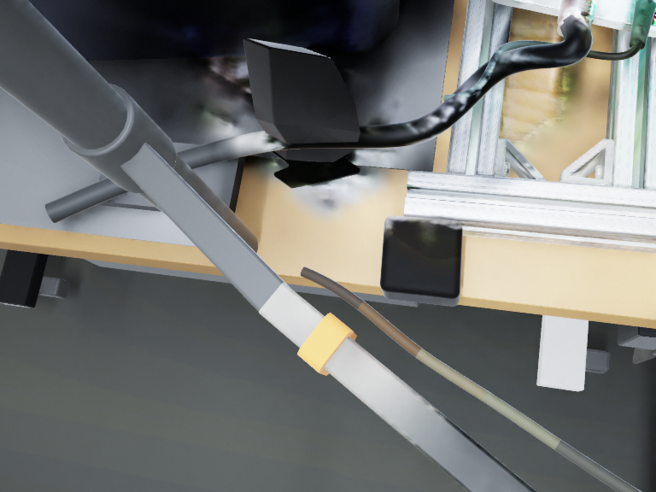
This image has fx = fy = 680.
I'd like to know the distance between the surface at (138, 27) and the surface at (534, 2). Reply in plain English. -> The surface at (138, 27) and the surface at (534, 2) sit about 334 millimetres from each other.
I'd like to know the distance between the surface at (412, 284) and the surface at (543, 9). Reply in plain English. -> The surface at (412, 284) and the surface at (543, 9) sit about 247 millimetres from each other.
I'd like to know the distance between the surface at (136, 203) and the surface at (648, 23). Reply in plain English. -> The surface at (136, 203) and the surface at (648, 23) sit about 440 millimetres from each other.
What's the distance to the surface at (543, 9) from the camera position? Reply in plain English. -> The depth of the surface at (543, 9) is 553 millimetres.
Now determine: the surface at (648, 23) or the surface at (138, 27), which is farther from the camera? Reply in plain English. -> For the surface at (648, 23) versus the surface at (138, 27), the deeper object is the surface at (138, 27).
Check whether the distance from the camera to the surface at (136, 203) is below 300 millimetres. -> no
